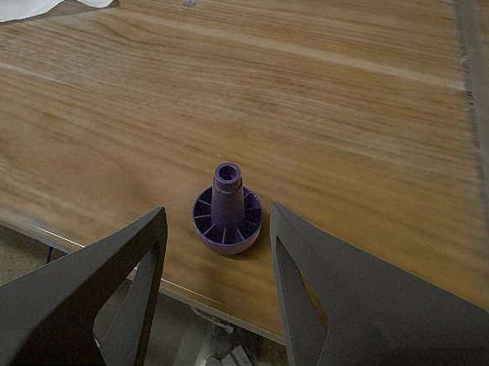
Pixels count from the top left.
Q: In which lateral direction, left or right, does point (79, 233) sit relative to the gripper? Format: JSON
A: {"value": "left"}
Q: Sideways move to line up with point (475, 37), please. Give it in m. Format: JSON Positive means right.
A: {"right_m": 0.232}
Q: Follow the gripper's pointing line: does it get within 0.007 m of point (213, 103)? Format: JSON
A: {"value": false}
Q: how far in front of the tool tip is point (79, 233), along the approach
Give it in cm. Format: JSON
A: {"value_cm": 2.3}
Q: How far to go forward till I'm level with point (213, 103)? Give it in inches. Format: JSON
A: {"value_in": 4.6}
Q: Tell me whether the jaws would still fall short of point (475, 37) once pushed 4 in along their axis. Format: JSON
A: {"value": true}
